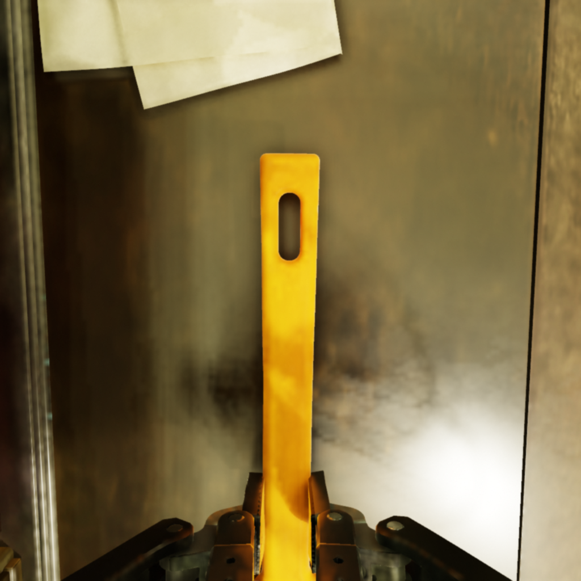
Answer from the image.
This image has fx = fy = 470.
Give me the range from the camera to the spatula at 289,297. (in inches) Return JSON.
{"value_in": 7.1}

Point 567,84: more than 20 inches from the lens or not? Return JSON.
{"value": false}

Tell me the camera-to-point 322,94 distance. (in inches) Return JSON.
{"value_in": 8.0}

